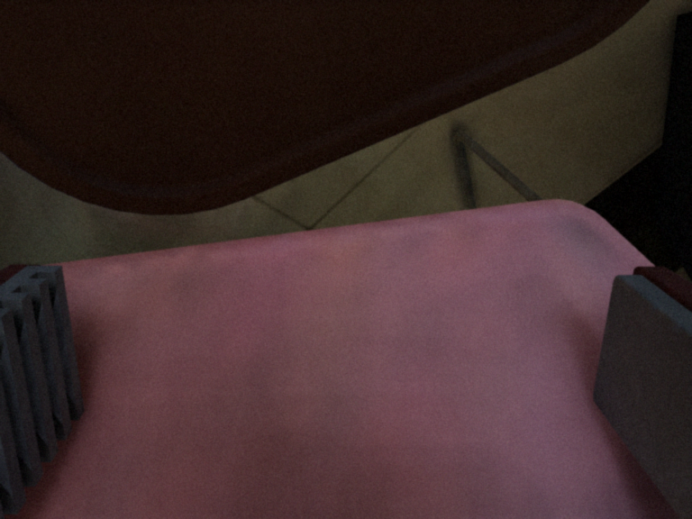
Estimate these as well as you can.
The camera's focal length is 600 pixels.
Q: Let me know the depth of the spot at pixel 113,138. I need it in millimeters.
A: 142
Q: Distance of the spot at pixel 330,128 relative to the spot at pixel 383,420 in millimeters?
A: 93
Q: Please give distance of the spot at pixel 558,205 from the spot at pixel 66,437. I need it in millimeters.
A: 91
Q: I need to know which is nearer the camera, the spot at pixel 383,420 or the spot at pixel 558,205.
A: spot at pixel 383,420
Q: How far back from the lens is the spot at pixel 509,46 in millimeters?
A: 149
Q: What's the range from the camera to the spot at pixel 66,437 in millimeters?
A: 72
